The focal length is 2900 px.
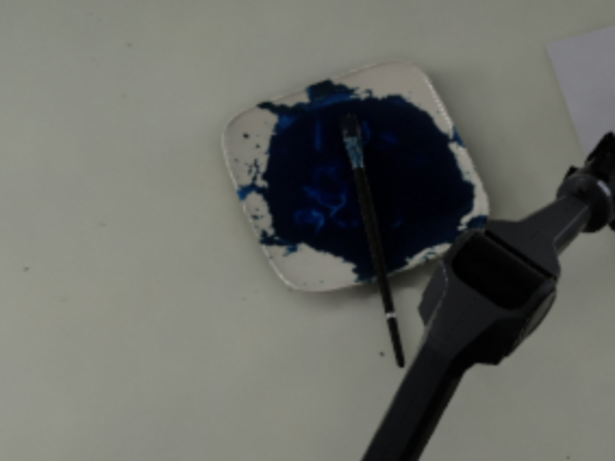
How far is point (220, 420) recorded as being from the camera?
2915 mm

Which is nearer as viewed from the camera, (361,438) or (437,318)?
(437,318)

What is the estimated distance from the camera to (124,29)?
10.287 feet

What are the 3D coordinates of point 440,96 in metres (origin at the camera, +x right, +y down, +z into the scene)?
(0.141, -0.142, 3.087)

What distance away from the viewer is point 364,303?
2.97m

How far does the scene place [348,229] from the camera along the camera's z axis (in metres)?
3.00

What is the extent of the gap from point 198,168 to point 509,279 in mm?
589

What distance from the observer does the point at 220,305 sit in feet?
9.76

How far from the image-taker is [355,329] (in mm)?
2960

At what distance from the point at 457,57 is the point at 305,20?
6.71 inches

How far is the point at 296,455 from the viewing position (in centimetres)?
289.5

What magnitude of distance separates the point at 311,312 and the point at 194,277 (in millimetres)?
128

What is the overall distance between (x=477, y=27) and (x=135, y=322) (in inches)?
19.76

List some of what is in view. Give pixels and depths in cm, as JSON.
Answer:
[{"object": "plate", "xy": [437, 203], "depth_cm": 301.1}, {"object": "black brush", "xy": [377, 251], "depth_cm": 296.5}]

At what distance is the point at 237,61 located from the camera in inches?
122.56

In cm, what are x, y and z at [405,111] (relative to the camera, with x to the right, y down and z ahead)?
(10.3, -12.5, 306.2)
